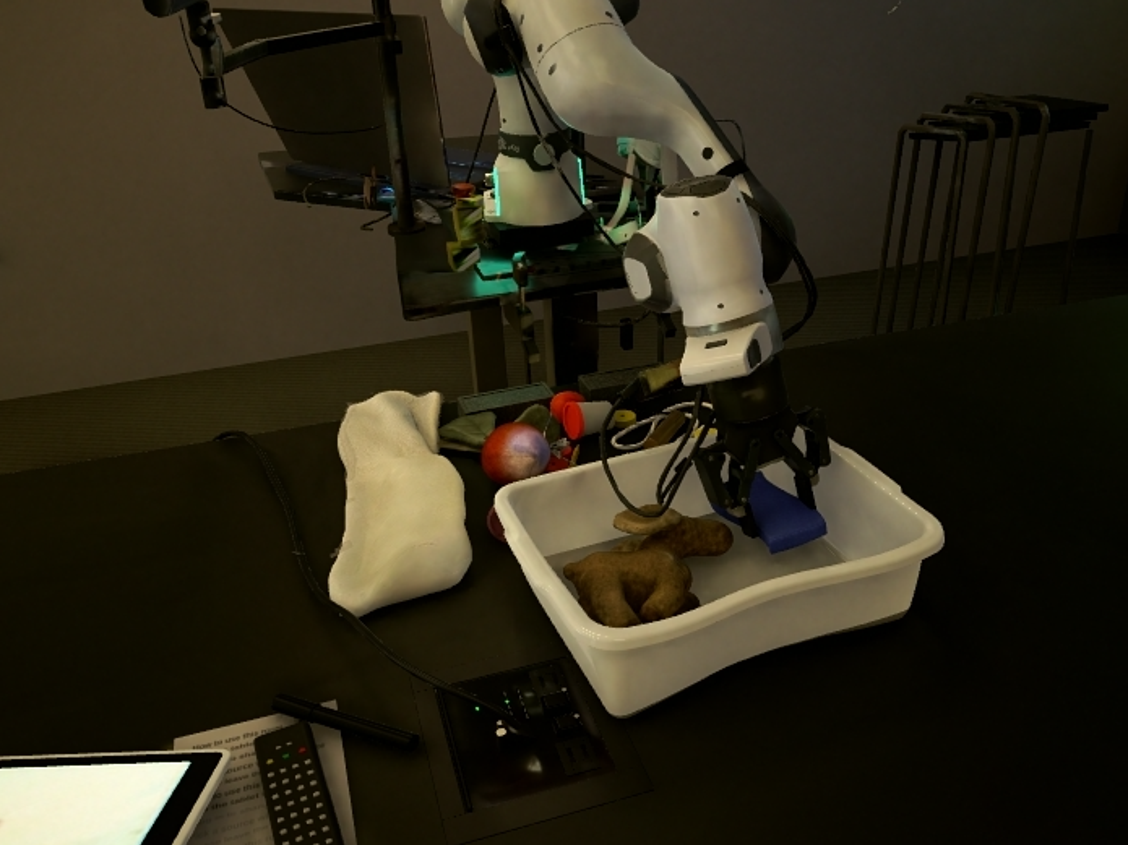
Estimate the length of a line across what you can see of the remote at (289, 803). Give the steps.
Actual size ≈ 4.6 cm
Edge pixels: (267, 810), (329, 793)
Size in pixels = √((329 − 267)² + (810 − 793)²) = 64 px
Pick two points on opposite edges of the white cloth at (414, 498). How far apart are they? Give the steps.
Actual size ≈ 13.8 cm
Edge pixels: (345, 507), (463, 492)
Size in pixels = √((463 − 345)² + (507 − 492)²) = 119 px
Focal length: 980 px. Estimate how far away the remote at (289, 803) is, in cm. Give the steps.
Depth = focal length × actual size / size in pixels = 980 × 4.6 / 64 = 70.4 cm
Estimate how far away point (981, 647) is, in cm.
89.2
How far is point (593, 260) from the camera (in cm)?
154.5
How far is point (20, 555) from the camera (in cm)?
107.5
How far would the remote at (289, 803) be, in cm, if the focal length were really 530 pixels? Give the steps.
Depth = focal length × actual size / size in pixels = 530 × 4.6 / 64 = 38.1 cm
